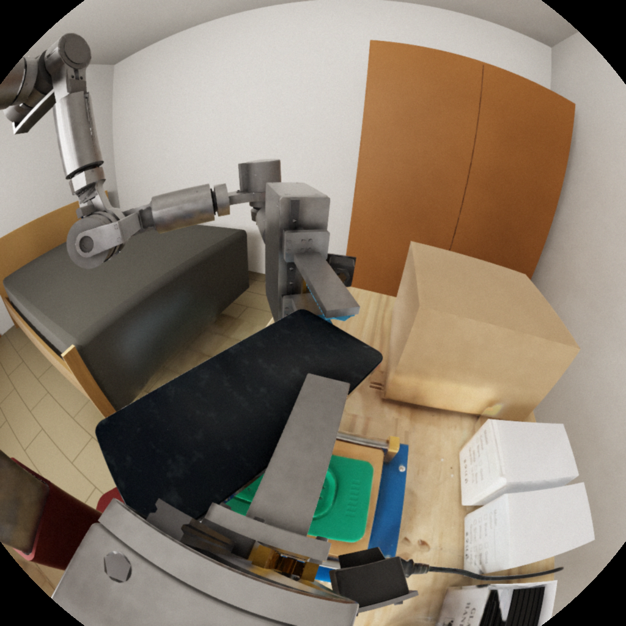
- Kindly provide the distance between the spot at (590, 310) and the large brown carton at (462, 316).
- 119.8 cm
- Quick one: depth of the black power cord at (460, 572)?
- 15.7 cm
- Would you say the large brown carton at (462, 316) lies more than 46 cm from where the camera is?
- No
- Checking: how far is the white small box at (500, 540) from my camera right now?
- 16.1 cm
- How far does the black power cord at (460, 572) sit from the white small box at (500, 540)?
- 5.6 cm
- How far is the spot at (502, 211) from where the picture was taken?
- 112.7 cm
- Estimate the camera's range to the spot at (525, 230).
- 112.5 cm
